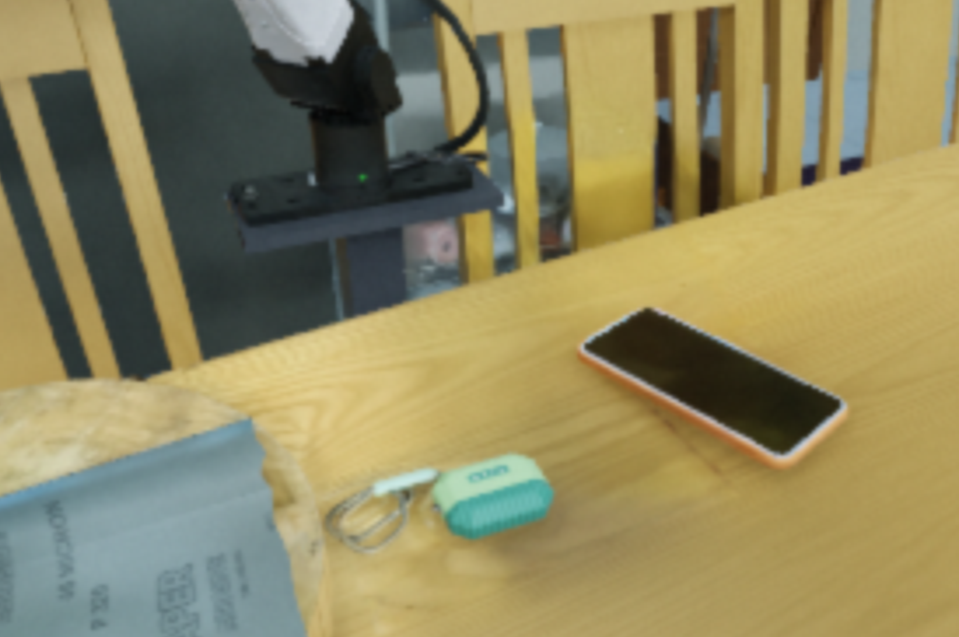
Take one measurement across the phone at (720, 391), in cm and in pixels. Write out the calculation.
Actual span ≈ 16.4 cm
Opposite edges: (598, 332), (820, 440)
Span in pixels = √((820 - 598)² + (440 - 332)²) = 247 px
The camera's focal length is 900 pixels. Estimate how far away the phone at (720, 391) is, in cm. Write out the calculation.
Depth = focal length × actual span / span in pixels = 900 × 16.4 / 247 = 59.8 cm
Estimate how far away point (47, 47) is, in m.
0.830
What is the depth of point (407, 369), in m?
0.605
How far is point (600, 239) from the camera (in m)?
1.052
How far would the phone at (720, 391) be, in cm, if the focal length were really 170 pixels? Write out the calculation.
Depth = focal length × actual span / span in pixels = 170 × 16.4 / 247 = 11.3 cm
